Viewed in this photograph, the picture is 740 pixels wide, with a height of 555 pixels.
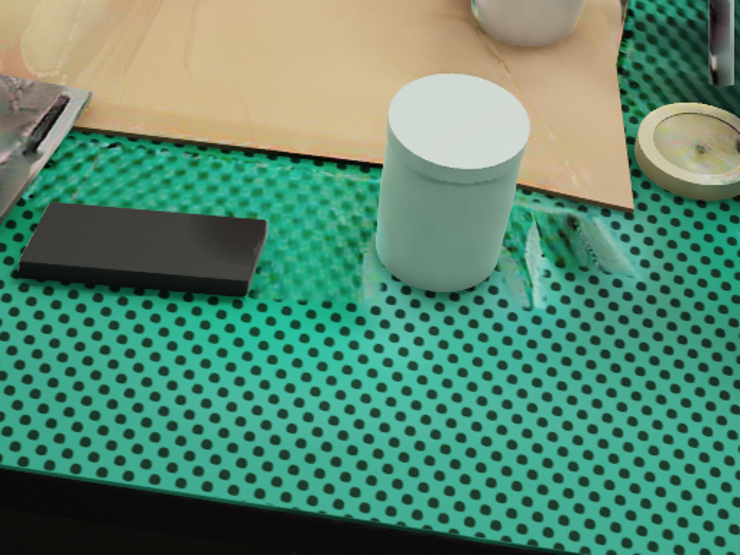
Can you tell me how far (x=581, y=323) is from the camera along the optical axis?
6.605ft

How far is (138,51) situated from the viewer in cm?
217.1

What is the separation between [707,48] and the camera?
2.262 m

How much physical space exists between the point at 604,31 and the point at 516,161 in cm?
34.3

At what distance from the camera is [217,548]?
2.804m

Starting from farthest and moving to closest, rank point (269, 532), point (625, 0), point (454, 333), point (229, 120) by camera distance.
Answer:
point (625, 0) > point (229, 120) > point (454, 333) > point (269, 532)

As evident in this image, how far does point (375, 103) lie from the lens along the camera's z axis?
215.6cm

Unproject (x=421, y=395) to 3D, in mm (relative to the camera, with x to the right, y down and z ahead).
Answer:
(37, 85, 1943)

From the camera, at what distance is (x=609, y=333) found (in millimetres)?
2009

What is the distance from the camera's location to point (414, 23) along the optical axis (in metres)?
2.233

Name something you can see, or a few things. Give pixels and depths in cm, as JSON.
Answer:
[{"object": "black rectangular box", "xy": [130, 236], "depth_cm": 199.9}, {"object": "jar", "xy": [447, 155], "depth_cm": 192.8}]

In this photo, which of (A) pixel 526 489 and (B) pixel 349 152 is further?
(B) pixel 349 152

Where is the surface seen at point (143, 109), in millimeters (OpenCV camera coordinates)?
(-177, -132, 2122)

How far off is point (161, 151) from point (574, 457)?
42.3cm

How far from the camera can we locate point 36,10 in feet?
7.197

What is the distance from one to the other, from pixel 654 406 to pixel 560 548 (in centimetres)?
15.9

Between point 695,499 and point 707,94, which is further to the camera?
point 707,94

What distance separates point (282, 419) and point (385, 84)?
1.227 feet
